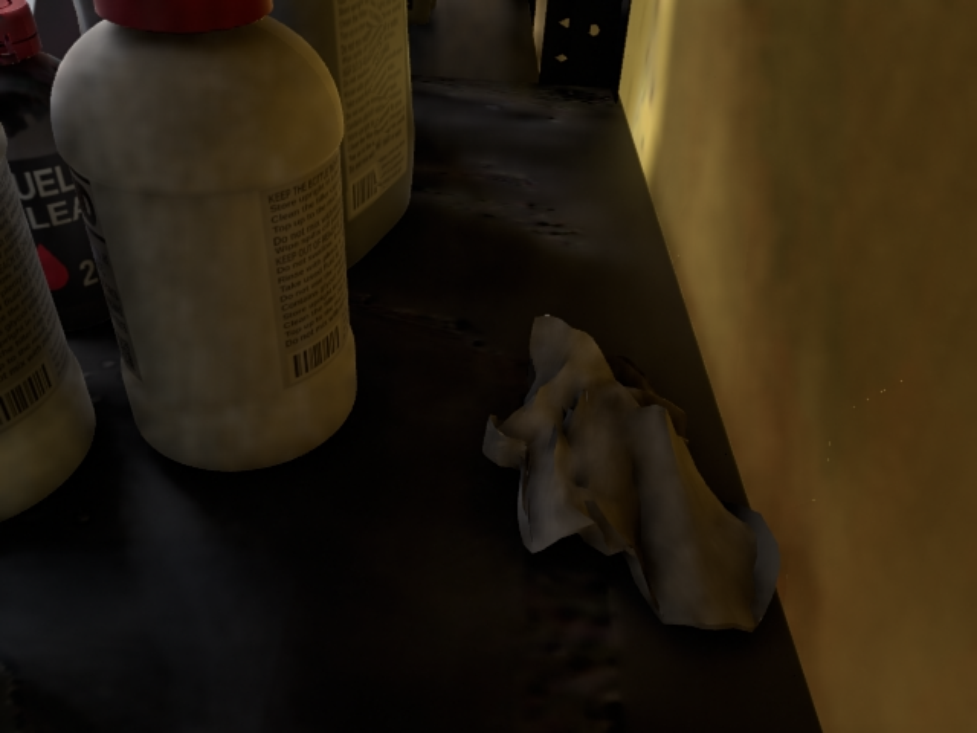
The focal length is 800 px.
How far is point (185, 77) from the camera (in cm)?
19.4
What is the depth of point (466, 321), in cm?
34.3
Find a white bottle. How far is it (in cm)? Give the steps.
Position in the image: (196, 275)
Edge pixels: (91, 249), (344, 236)
Size in the image = √((344 - 91)² + (249 - 236)²) = 253 px
Physical size ≈ 7.1 cm
Depth = focal length × physical size / size in the image = 800 × 7.1 / 253 = 22.5 cm
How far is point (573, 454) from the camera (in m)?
0.248
